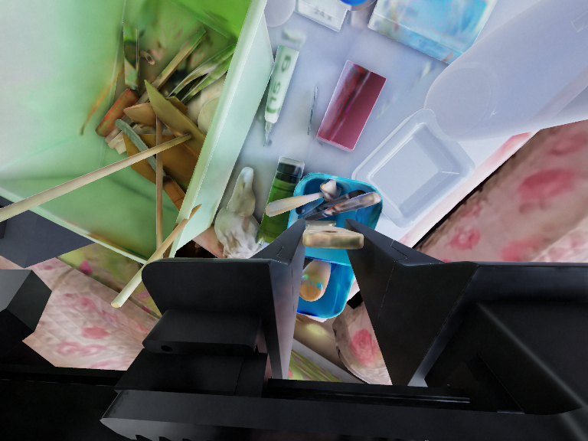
In this image, the depth of the olive-brown pointed strip at 173,114 is roughly 233 mm.
From where the picture was taken, the red packet at 357,102 is about 225 mm away.
Looking through the camera, the square shallow dish at 437,168 is about 257 mm away.
Measured from the camera, the crumpled cloth rag at 243,227 is 275 mm away.
Of the spot at pixel 446,223 and the spot at pixel 57,171, the lower depth value goes to the spot at pixel 57,171.
By my estimate, the spot at pixel 393,403 is 35 mm from the camera.
In the comparison between the spot at pixel 160,229 and the spot at pixel 536,344, the closer to the camera is the spot at pixel 536,344.
